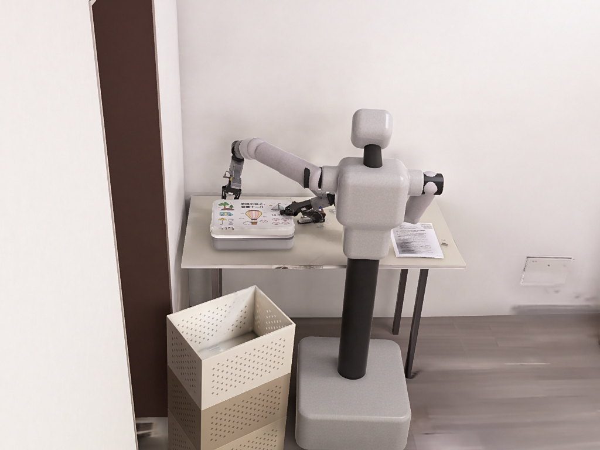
A straight line from the hard suitcase at (251,225) to the stacking basket at (202,336) would be 0.51 m long.
From the lens, the point at (73,290) is about 1.25 m away.
As the crow flies, the point at (483,334) to the point at (352,98) is 1.51 m.
Measured point to point, the point at (73,290) and the point at (104,61) are 1.28 m apart.
The camera is separated from the stacking basket at (202,336) by 2.82 m.
The photo places the hard suitcase at (251,225) at a depth of 2.96 m.
A string stretched from the point at (231,84) to the point at (549,246) would measure 1.90 m.
